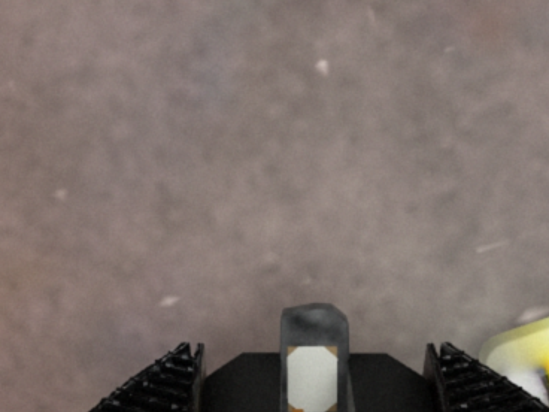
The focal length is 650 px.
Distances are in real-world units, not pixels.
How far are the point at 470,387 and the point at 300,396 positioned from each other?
0.039 meters

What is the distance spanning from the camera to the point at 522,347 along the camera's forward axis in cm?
18.1

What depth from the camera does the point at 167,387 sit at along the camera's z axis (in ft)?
0.419

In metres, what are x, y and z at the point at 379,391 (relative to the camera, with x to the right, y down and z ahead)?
(0.021, 0.038, 0.131)

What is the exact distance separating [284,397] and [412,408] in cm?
3.1

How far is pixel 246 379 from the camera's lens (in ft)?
0.444

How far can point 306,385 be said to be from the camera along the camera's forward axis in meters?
0.144

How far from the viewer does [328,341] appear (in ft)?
0.465

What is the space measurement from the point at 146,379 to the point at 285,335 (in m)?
0.031

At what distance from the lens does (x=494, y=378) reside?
124mm

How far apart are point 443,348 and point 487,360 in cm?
5.5

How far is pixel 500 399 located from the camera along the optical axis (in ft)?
0.393

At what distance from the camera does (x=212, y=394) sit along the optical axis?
13.1 cm

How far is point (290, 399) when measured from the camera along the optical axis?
0.475 ft

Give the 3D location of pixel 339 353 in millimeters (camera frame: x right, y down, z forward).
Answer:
(14, 32, 142)

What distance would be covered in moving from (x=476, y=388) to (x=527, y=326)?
0.237 feet

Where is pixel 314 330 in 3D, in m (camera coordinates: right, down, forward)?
(0.009, 0.027, 0.141)
